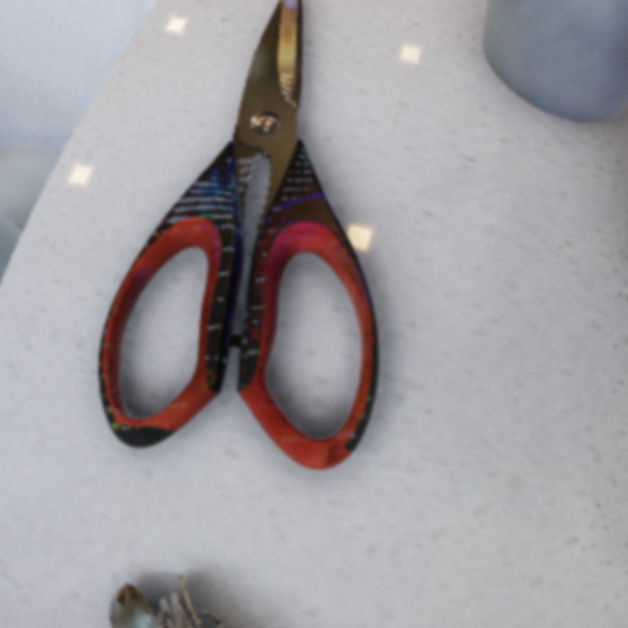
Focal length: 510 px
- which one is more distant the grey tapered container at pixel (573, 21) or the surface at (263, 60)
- The surface at (263, 60) lies farther out.
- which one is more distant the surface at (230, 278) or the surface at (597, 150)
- The surface at (597, 150) lies farther out.
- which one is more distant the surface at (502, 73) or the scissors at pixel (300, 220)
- The surface at (502, 73) lies farther out.
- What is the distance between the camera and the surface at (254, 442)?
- 16.0 centimetres.
